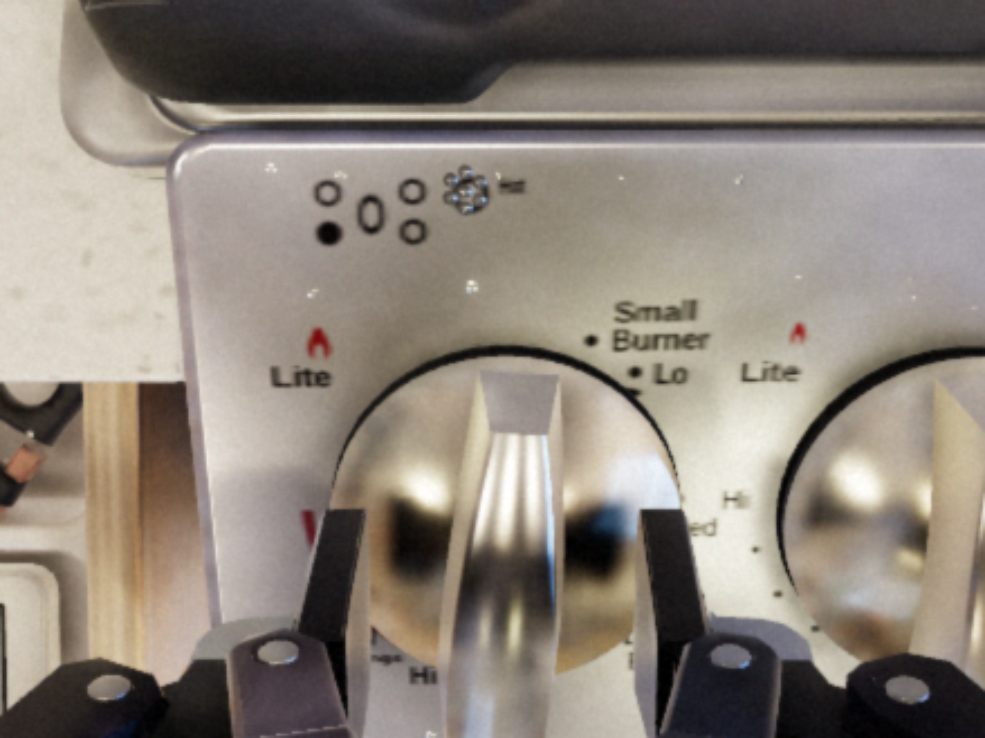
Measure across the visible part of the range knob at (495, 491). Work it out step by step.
Actual size ≈ 5.2 cm
Edges: (422, 363), (592, 659)
Size in pixels = √((592 - 422)² + (659 - 363)²) = 341 px
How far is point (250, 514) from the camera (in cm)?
23.9
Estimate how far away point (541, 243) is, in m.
0.22
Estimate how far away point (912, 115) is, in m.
0.23
